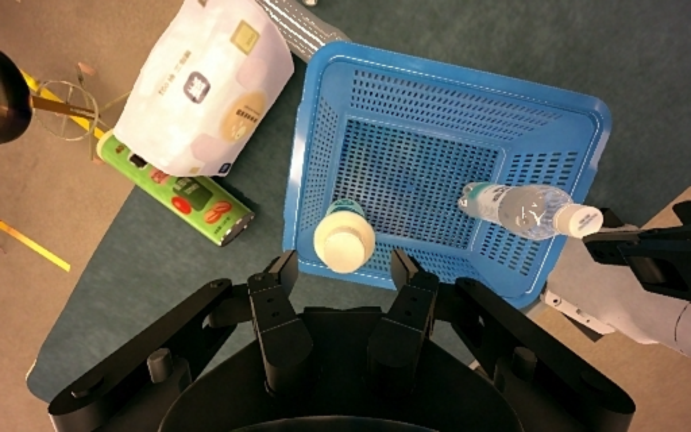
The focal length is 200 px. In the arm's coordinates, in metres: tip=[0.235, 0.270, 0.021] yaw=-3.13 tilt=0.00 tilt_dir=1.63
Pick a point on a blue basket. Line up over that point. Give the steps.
Blue basket: at (323, 78)
Spot straight below the gripper: (344, 246)
Gap right in the image ≈ -0.023 m
Gap up in the image ≈ 0.163 m
Image right, in the arm's axes = (cos(yaw), sin(yaw)) = (cos(-3.13), sin(-3.13)) = (-1.000, -0.012)
Image up, in the arm's axes = (-sin(yaw), cos(yaw)) = (0.012, -1.000)
Move = gap right × image right + gap up × image up = -0.023 × (-1.000, -0.012) + 0.163 × (0.012, -1.000) = (0.025, -0.163) m
New position = tip + move = (0.235, 0.270) + (0.025, -0.163) = (0.260, 0.107) m
Length of the move = √(0.025² + (-0.163)²) = 0.165 m
Lined up already (within 0.02 m)? 0.165 ≥ 0.02, so no
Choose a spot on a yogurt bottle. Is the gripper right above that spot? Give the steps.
Yogurt bottle: at (355, 215)
Spot straight below the gripper: (344, 246)
Gap right in the image ≈ 0.011 m
Gap up in the image ≈ 0.022 m
Image right, in the arm's axes = (cos(yaw), sin(yaw)) = (cos(-3.13), sin(-3.13)) = (-1.000, -0.012)
Image up, in the arm's axes = (-sin(yaw), cos(yaw)) = (0.012, -1.000)
Move = gap right × image right + gap up × image up = 0.011 × (-1.000, -0.012) + 0.022 × (0.012, -1.000) = (-0.011, -0.022) m
New position = tip + move = (0.235, 0.270) + (-0.011, -0.022) = (0.224, 0.248) m
Length of the move = √((-0.011)² + (-0.022)²) = 0.025 m
Lined up (within 0.02 m)? 0.025 ≥ 0.02, so no
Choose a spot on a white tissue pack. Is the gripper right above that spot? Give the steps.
White tissue pack: at (196, 134)
Spot straight below the gripper: (344, 246)
Gap right in the image ≈ -0.165 m
Gap up in the image ≈ 0.106 m
Image right, in the arm's axes = (cos(yaw), sin(yaw)) = (cos(-3.13), sin(-3.13)) = (-1.000, -0.012)
Image up, in the arm's axes = (-sin(yaw), cos(yaw)) = (0.012, -1.000)
Move = gap right × image right + gap up × image up = -0.165 × (-1.000, -0.012) + 0.106 × (0.012, -1.000) = (0.166, -0.104) m
New position = tip + move = (0.235, 0.270) + (0.166, -0.104) = (0.401, 0.166) m
Length of the move = √(0.166² + (-0.104)²) = 0.196 m
Lined up (within 0.02 m)? 0.196 ≥ 0.02, so no
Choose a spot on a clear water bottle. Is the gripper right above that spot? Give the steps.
Clear water bottle: at (541, 204)
Spot straight below the gripper: (344, 246)
Gap right in the image ≈ 0.197 m
Gap up in the image ≈ 0.032 m
Image right, in the arm's axes = (cos(yaw), sin(yaw)) = (cos(-3.13), sin(-3.13)) = (-1.000, -0.012)
Image up, in the arm's axes = (-sin(yaw), cos(yaw)) = (0.012, -1.000)
Move = gap right × image right + gap up × image up = 0.197 × (-1.000, -0.012) + 0.032 × (0.012, -1.000) = (-0.197, -0.034) m
New position = tip + move = (0.235, 0.270) + (-0.197, -0.034) = (0.038, 0.236) m
Length of the move = √((-0.197)² + (-0.034)²) = 0.200 m
Lined up (within 0.02 m)? 0.200 ≥ 0.02, so no
